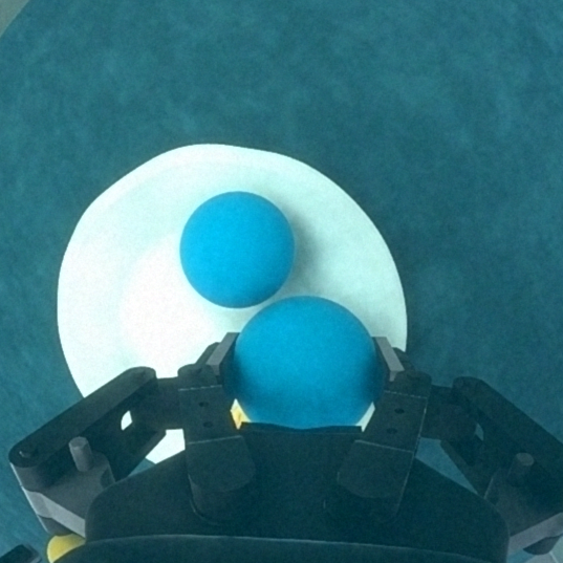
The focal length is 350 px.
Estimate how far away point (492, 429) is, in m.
0.080
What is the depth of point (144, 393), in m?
0.096
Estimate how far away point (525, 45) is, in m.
0.146
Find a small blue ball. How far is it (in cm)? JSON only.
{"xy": [250, 233], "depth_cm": 12.6}
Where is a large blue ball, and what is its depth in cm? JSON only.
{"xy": [288, 351], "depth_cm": 11.6}
